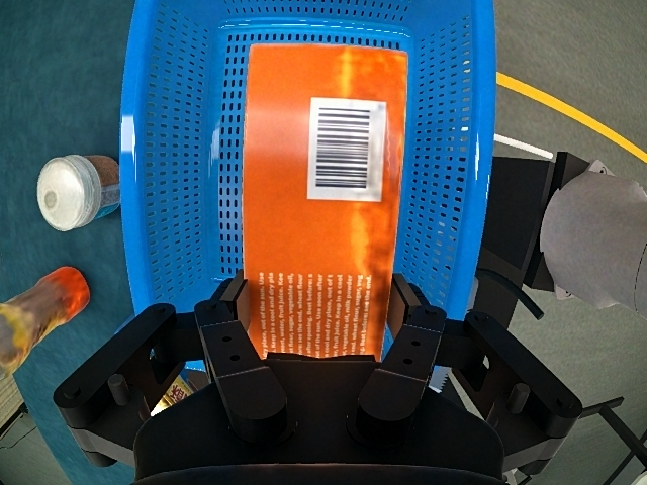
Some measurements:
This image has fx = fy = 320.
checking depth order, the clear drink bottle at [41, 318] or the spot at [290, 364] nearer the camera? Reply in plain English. That's the spot at [290, 364].
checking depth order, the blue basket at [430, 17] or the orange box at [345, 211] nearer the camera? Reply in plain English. That's the orange box.
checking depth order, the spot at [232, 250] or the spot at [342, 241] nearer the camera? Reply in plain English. That's the spot at [342, 241].
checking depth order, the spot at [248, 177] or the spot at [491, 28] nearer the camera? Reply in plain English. That's the spot at [248, 177].
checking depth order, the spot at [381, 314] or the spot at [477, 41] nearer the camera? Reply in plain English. That's the spot at [381, 314].
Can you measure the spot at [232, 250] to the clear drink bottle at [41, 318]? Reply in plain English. Somewhere around 233 millimetres.
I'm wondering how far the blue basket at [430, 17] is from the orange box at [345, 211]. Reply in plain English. 229 millimetres
